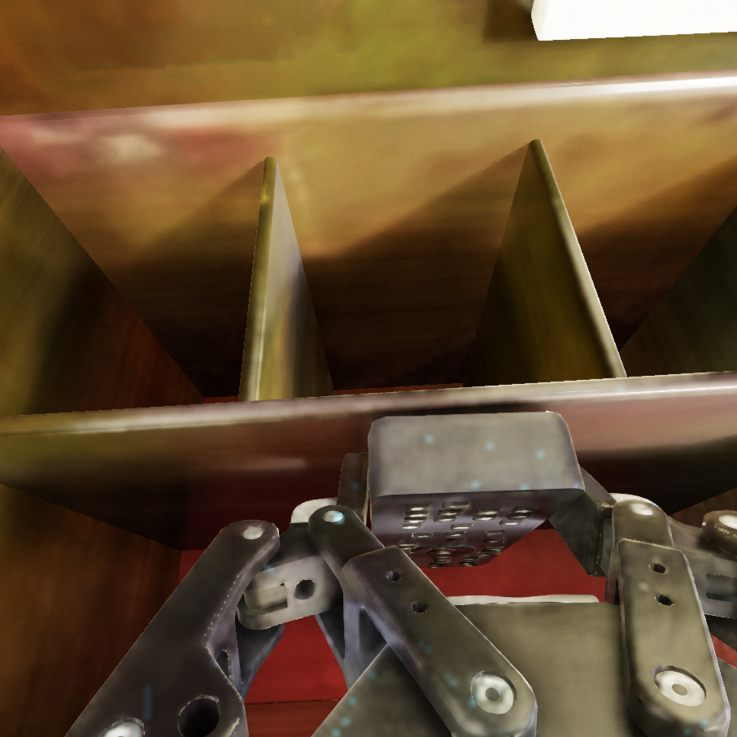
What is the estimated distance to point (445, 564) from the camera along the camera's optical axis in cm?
23.2

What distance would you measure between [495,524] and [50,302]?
8.95 inches

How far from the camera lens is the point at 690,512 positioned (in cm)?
30.9

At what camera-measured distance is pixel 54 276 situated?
9.22 inches

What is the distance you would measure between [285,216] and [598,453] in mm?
178

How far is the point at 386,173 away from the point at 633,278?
0.184 metres

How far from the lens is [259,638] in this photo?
0.355ft

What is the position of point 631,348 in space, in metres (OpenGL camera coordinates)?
(0.207, 0.016, -0.365)

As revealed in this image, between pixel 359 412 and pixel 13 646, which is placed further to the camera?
pixel 13 646

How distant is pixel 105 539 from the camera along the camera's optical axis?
0.878 feet

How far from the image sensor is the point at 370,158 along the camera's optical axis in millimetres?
215

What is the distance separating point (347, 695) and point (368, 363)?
12.45 inches

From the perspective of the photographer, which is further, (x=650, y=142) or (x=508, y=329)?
(x=508, y=329)

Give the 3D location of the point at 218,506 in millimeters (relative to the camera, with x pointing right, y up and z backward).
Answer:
(-78, -72, -247)

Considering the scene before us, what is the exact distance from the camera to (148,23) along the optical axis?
0.552 feet

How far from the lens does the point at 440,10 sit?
168 mm

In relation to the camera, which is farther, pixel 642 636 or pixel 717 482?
pixel 717 482
